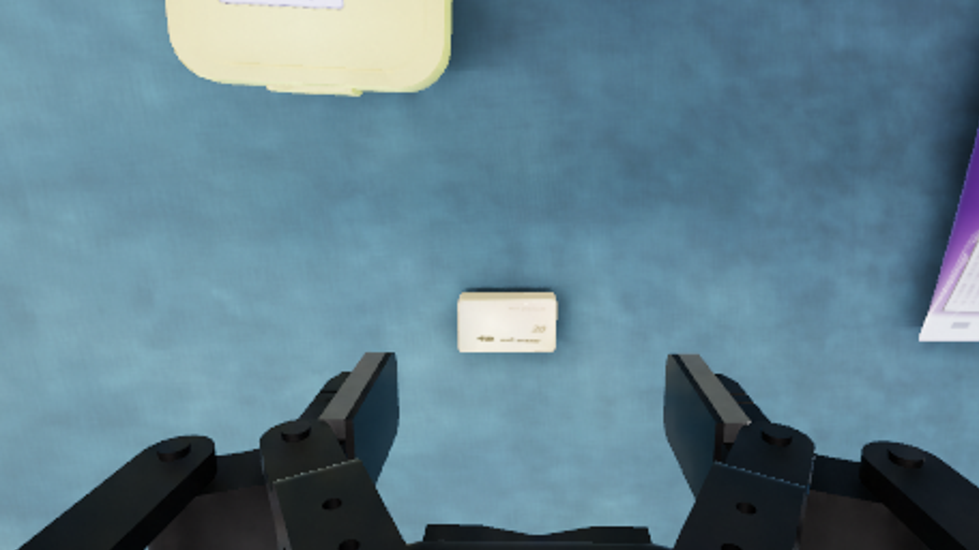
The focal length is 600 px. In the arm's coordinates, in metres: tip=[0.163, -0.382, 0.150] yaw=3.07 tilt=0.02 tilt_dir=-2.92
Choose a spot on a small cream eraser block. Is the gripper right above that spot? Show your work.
Small cream eraser block: pixel (488, 327)
Spot straight below the gripper: (521, 269)
Error right in the picture: about -0.014 m
Error up in the picture: about -0.023 m
Picture right, in the arm's axes = (cos(yaw), sin(yaw)) = (cos(3.07), sin(3.07)) = (-0.997, 0.072)
Picture up, in the arm's axes = (-sin(yaw), cos(yaw)) = (-0.072, -0.997)
Move = error right * picture right + error up * picture up = -0.014 * (-0.997, 0.072) + (-0.023) * (-0.072, -0.997) = (0.016, 0.022) m
Goal = tip + move = (0.163, -0.382) + (0.016, 0.022) = (0.179, -0.360) m
Distance to move = sqrt(0.016^2 + 0.022^2) = 0.027 m
Lined up (within 0.02 m)? 0.027 >= 0.02, so no
